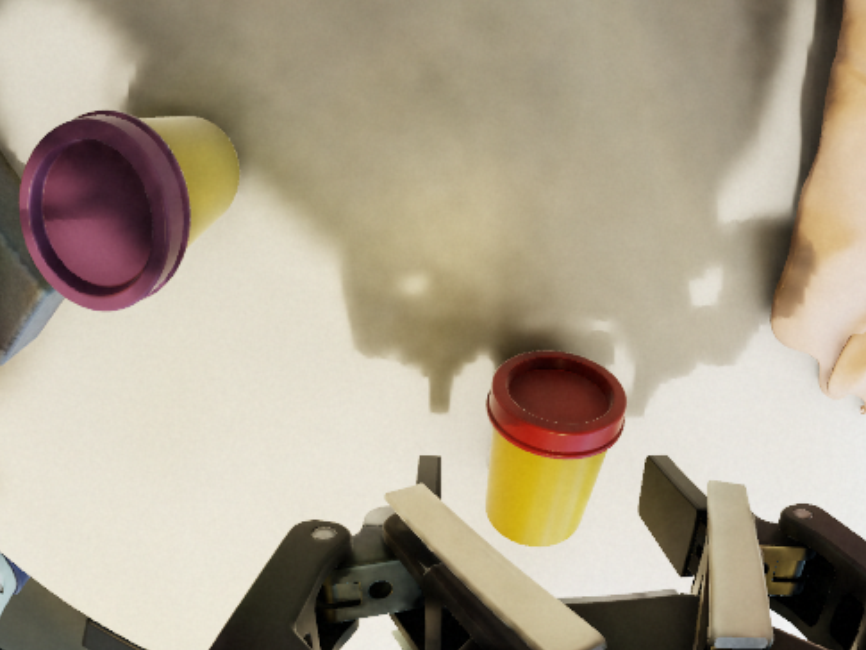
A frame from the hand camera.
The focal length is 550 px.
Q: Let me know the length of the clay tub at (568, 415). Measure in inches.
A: It measures roughly 2.6 inches.
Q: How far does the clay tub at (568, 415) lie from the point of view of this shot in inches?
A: I'd estimate 6.3 inches.
